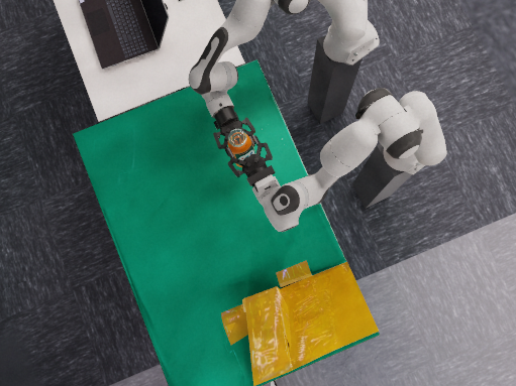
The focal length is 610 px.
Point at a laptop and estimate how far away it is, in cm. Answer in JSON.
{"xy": [119, 7], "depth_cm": 254.3}
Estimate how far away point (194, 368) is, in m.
2.237
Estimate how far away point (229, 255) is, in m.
2.321
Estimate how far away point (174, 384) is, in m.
2.227
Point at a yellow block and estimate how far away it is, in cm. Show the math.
Position in the image: (330, 313)
Endpoints: (248, 337), (359, 287)
Size in the image = sqrt((359 - 248)**2 + (337 - 287)**2) = 122 px
Physical size ~ 45.2 cm
Depth = focal length * physical size / size in the image = 610 * 45.2 / 122 = 226.0 cm
